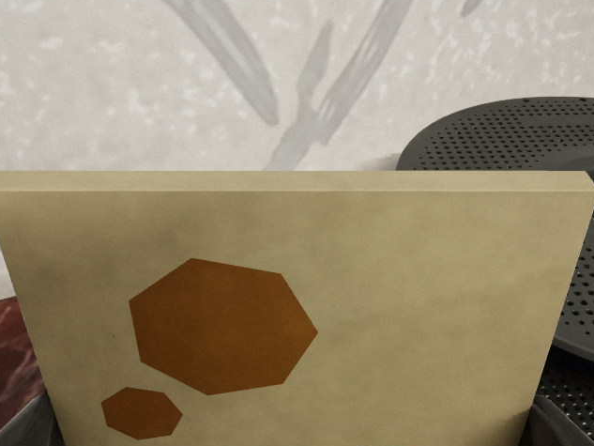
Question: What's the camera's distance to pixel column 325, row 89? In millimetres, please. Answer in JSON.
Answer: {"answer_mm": 383}

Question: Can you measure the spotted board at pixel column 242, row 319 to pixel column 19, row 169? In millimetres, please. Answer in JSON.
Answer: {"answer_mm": 275}

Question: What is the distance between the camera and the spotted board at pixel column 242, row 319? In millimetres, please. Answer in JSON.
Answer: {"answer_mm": 92}

